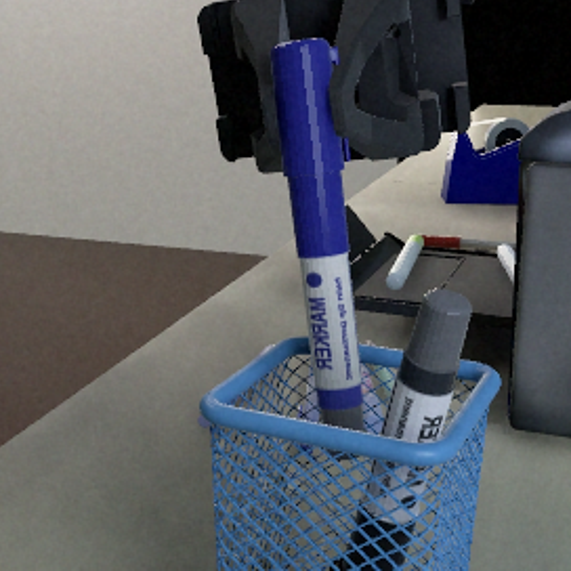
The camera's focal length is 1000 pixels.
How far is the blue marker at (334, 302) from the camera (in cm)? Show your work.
Actual size ≈ 1.6 cm
Edges: (304, 306), (352, 300)
Size in the image = √((352 − 304)² + (306 − 300)²) = 48 px
Depth = focal length × actual size / size in the image = 1000 × 1.6 / 48 = 33.3 cm
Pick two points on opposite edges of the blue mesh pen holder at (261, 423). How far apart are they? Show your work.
Actual size ≈ 8.5 cm
Edges: (212, 453), (482, 453)
Size in the image = 482 − 212 = 270 px
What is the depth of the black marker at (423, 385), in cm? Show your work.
Actual size ≈ 4.3 cm
Edges: (408, 440), (451, 290)
Size in the image = √((451 − 408)² + (440 − 290)²) = 156 px
Depth = focal length × actual size / size in the image = 1000 × 4.3 / 156 = 27.6 cm
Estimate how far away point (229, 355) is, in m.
0.636
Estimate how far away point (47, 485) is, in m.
0.460
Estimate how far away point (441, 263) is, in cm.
75.0
